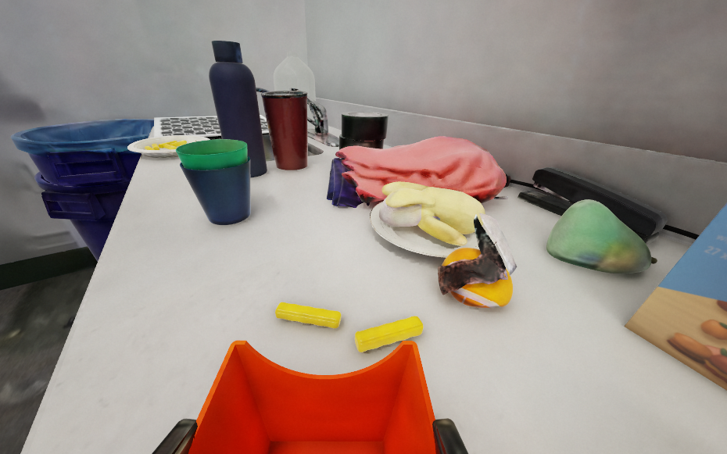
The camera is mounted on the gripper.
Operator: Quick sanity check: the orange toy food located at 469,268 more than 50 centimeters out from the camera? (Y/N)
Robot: N.
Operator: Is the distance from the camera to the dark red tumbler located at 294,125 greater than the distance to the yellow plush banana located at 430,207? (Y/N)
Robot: Y.
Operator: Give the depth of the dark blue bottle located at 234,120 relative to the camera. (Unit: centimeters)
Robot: 42.7
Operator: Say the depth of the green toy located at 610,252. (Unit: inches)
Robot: 10.5
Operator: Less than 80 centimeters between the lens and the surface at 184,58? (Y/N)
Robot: N.
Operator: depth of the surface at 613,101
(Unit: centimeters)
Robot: 37.5
